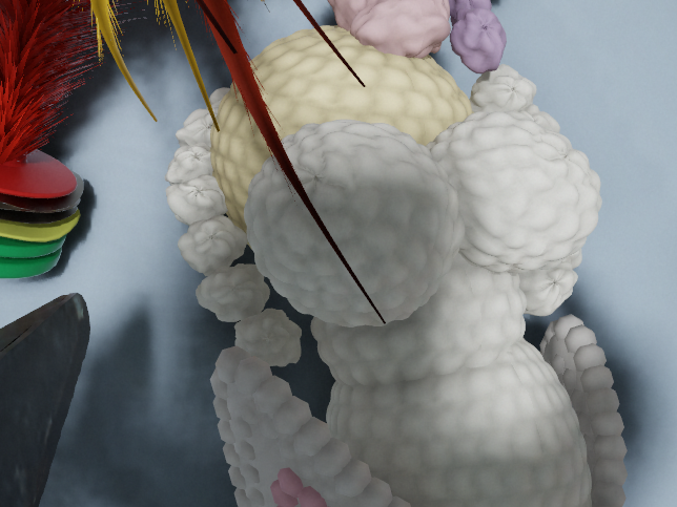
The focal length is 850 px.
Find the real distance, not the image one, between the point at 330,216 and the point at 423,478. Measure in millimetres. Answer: Looks like 48 mm.
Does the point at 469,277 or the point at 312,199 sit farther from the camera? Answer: It would be the point at 469,277.
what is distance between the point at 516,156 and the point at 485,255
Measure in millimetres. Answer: The distance is about 17 mm.
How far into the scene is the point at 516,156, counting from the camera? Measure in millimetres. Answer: About 133 mm from the camera.
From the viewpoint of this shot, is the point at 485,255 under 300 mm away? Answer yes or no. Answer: Yes
